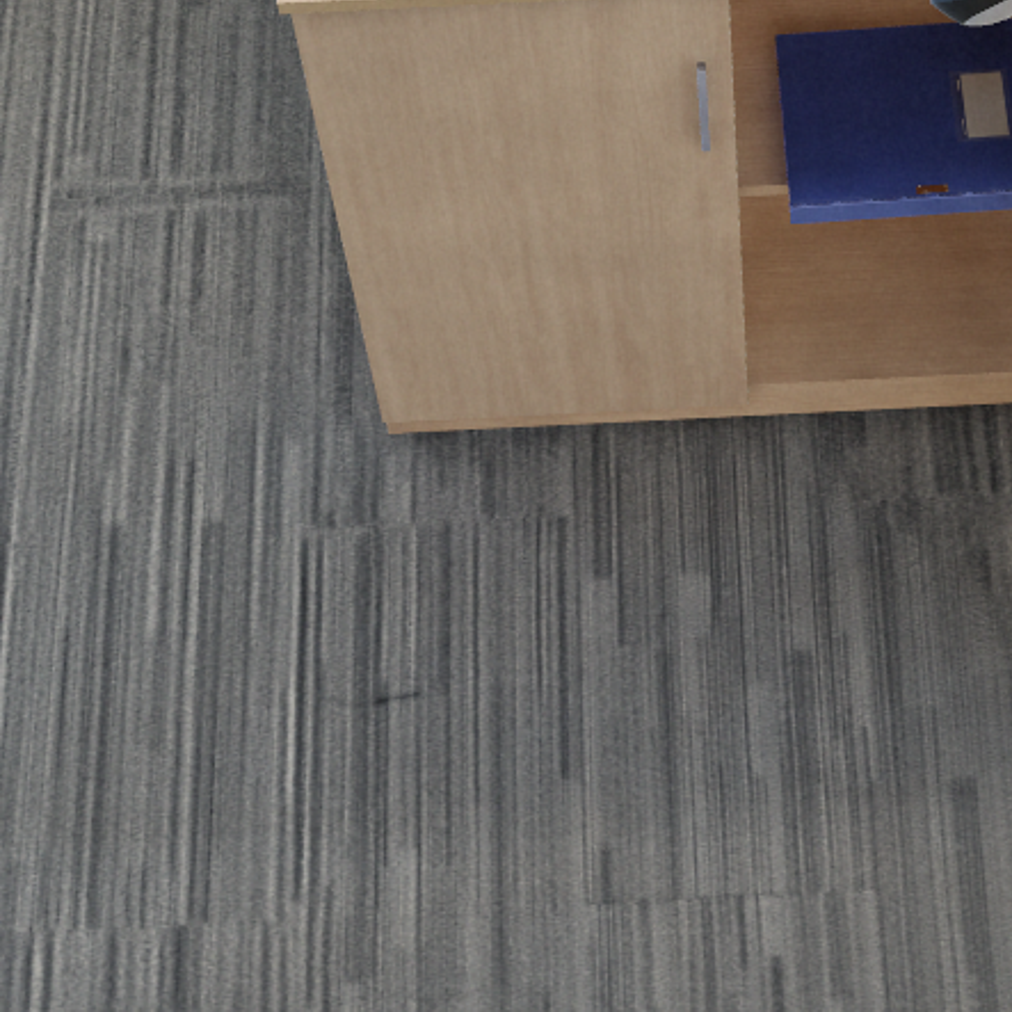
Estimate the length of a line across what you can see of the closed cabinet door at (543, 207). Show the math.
Physical span ≈ 44.0 cm
Edges: (336, 218), (737, 198)
Apparent span = √((737 - 336)² + (218 - 198)²) = 401 px
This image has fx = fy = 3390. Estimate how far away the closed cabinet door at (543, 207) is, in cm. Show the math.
Distance = focal length × physical span / apparent span = 3390 × 44.0 / 401 = 372.0 cm
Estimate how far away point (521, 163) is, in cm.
364.0
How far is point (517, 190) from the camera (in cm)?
368.3
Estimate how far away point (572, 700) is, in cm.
393.9
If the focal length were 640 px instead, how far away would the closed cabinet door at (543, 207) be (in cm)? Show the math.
Distance = focal length × physical span / apparent span = 640 × 44.0 / 401 = 70.2 cm
